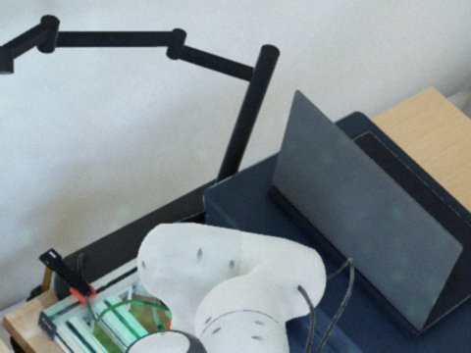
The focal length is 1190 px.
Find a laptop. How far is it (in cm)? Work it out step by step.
Location: (328, 189)
Opposite edges: (286, 126), (462, 302)
Apparent size = √((462 − 286)² + (302 − 126)²) = 249 px
Physical size ≈ 40.6 cm
Depth = focal length × physical size ÷ apparent size = 1190 × 40.6 ÷ 249 = 194.0 cm
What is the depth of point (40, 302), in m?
1.93
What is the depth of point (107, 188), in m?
2.50
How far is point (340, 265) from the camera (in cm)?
191.4
